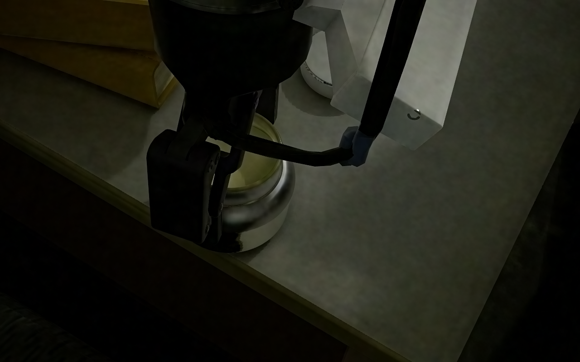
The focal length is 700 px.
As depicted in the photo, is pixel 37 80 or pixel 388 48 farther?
pixel 37 80

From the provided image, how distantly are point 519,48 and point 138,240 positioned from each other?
0.413 m

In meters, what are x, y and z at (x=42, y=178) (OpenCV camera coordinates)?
(-0.267, -0.003, 0.762)

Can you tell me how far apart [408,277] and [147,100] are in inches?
8.35

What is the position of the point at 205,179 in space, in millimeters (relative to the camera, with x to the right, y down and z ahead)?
(-37, -1, 311)

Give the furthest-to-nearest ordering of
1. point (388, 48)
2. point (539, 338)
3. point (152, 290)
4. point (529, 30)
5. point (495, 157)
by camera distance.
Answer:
point (539, 338), point (152, 290), point (529, 30), point (495, 157), point (388, 48)

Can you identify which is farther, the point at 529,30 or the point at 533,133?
the point at 529,30

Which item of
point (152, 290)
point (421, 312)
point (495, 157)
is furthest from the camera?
point (152, 290)

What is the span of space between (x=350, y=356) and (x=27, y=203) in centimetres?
41.9

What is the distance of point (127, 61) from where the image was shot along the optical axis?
1.522ft

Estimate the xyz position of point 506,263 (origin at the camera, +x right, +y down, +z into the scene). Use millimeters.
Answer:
(295, 113, 960)

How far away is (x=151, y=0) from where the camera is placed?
293 millimetres

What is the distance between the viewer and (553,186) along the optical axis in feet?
3.412

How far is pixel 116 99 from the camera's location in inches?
19.57

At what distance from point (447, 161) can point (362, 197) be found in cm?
7.0

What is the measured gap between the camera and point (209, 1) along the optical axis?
25.8cm

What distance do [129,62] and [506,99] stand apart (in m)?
0.274

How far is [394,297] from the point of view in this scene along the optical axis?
426mm

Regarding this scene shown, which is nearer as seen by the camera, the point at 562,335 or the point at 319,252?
the point at 319,252

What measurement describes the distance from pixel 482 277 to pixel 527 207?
0.066 meters

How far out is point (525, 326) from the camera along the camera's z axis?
0.909 metres

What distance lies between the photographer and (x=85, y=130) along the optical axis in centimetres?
47.9

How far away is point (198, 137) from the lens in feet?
1.035
